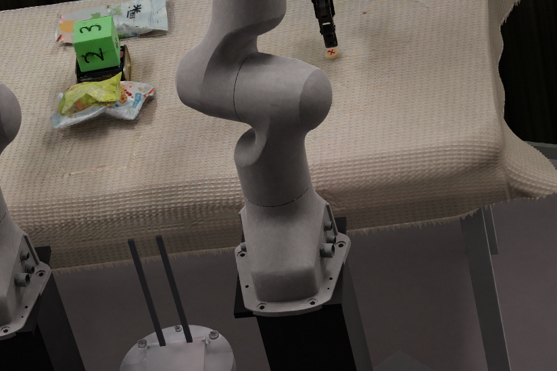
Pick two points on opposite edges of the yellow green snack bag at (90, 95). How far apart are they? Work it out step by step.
Physical span ~ 11.3 cm
Endpoints: (58, 104), (120, 87)
Span in pixels = sqrt((120 - 58)**2 + (104 - 87)**2) = 64 px
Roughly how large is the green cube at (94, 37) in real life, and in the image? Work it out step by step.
Physical span ~ 9.3 cm
Endpoints: (91, 19), (101, 68)
Span in pixels = sqrt((101 - 91)**2 + (68 - 19)**2) = 50 px
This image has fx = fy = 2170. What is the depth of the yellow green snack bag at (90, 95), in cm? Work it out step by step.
Distance from the camera = focal length * physical span / span in pixels = 2170 * 11.3 / 64 = 383.1 cm
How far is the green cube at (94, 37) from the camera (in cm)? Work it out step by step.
Distance from the camera = focal length * physical span / span in pixels = 2170 * 9.3 / 50 = 403.6 cm
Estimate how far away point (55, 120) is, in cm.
385.5
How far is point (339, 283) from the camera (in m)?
3.389
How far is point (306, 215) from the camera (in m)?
3.379
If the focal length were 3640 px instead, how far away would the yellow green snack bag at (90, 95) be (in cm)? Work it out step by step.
Distance from the camera = focal length * physical span / span in pixels = 3640 * 11.3 / 64 = 642.7 cm
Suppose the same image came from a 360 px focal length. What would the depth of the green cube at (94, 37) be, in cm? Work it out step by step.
Distance from the camera = focal length * physical span / span in pixels = 360 * 9.3 / 50 = 67.0 cm
